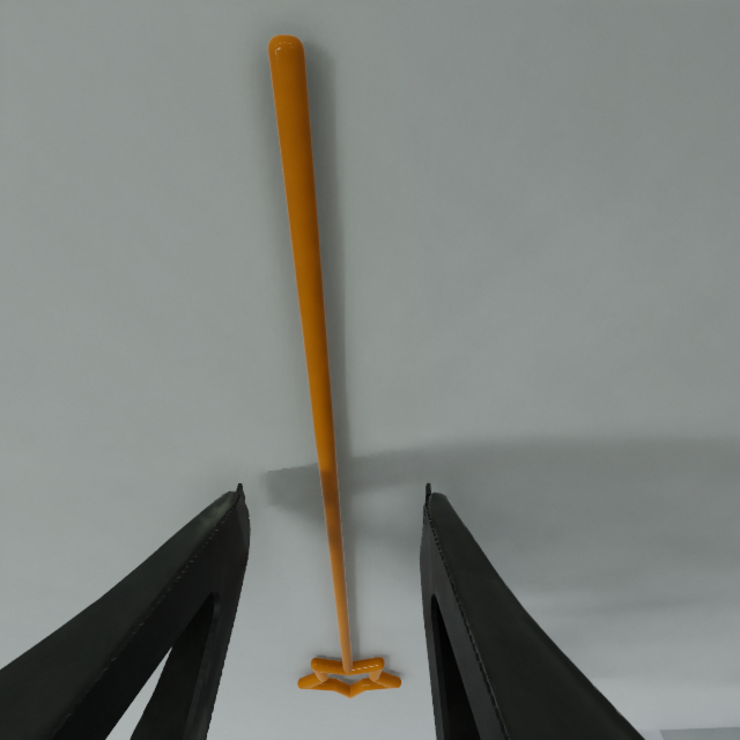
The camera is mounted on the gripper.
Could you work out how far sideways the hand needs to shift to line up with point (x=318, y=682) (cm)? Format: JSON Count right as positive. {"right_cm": -1.5}
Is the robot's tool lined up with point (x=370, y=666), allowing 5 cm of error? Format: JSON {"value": false}
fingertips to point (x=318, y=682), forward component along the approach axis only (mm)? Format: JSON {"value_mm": 22}
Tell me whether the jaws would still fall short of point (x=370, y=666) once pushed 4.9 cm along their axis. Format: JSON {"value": false}
